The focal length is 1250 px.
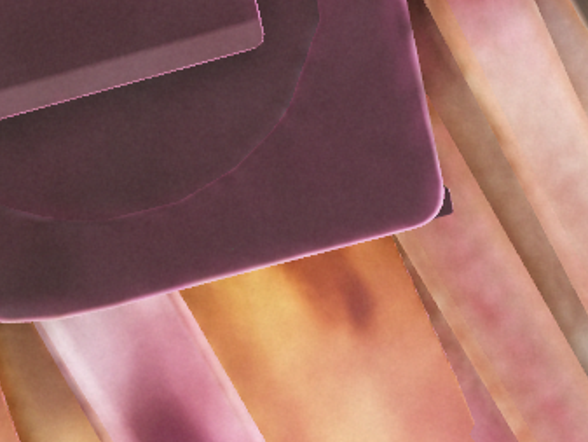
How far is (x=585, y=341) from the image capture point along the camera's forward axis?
189mm

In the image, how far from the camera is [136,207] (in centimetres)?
13.1

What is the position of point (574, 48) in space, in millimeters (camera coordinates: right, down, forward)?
(38, -24, 175)

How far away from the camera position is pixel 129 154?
5.07 inches

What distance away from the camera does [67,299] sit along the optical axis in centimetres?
13.4

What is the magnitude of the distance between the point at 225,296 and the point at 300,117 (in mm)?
49

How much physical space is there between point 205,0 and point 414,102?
2.7cm

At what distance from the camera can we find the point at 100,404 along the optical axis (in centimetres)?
17.5

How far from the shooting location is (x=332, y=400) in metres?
0.18

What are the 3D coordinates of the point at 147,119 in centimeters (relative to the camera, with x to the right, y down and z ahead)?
(-1.5, -1.0, 12.8)

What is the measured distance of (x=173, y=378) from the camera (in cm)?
17.6

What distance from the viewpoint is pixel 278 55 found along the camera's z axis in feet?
0.42

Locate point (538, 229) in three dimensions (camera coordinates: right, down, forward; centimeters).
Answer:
(3.4, 0.1, 18.3)

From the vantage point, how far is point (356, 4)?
0.425ft
